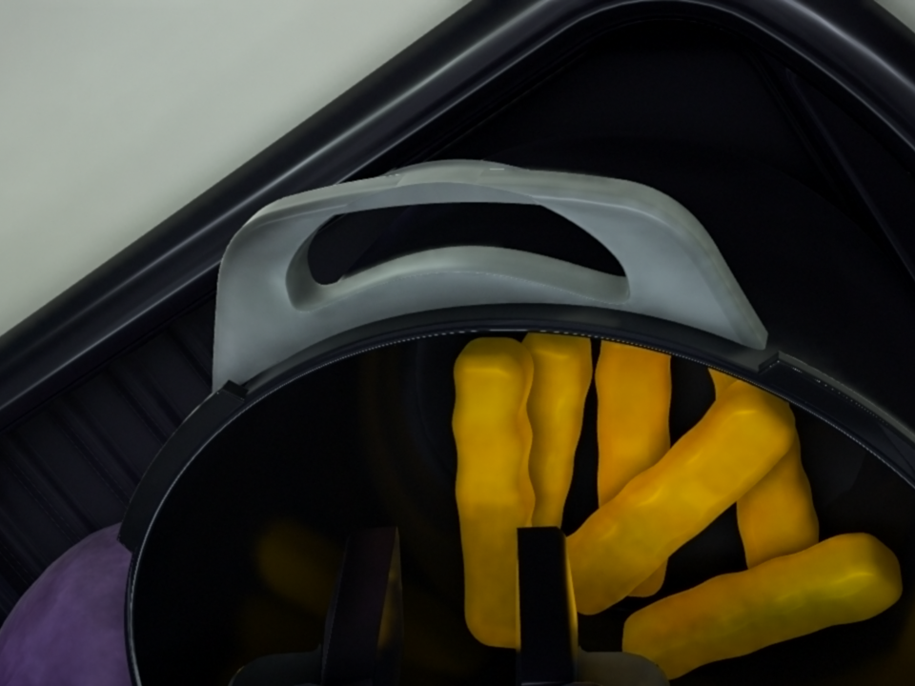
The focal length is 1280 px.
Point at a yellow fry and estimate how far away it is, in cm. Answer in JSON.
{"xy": [489, 586], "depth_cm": 21.4}
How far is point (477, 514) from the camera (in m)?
0.21
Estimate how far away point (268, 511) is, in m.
0.20
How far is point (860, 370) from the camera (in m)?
0.14
